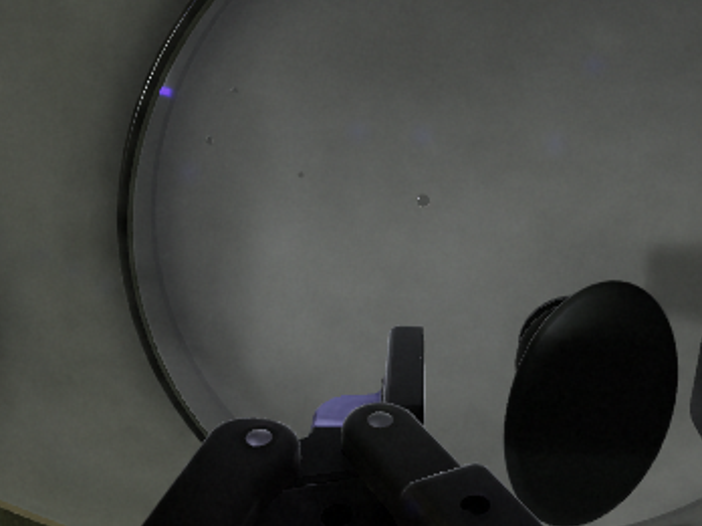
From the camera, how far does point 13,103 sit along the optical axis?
195mm

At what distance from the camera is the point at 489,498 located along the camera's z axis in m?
0.09

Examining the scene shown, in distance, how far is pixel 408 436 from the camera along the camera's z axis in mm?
112

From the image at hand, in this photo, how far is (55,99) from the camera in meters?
0.19

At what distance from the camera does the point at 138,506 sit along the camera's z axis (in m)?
0.27

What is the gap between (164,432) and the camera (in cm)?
24.8

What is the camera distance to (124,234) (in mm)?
195

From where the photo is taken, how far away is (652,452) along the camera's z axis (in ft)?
0.48

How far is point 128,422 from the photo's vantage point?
0.814 feet
